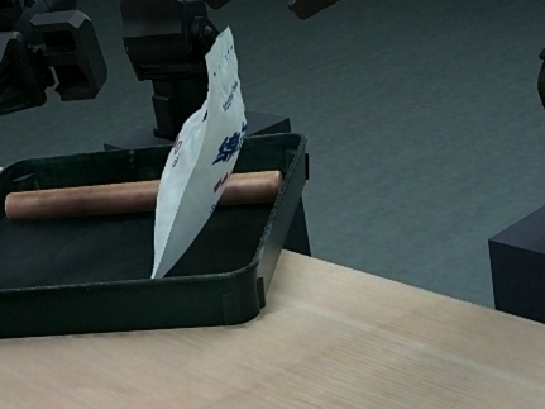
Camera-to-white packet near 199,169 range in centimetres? 74.4 centimetres.
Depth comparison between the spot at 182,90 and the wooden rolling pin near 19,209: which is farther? The spot at 182,90.
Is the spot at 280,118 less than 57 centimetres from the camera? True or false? False.
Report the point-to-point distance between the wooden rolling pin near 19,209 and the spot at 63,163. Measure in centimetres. 7.7 centimetres.
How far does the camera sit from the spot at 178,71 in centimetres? 111.2 centimetres.
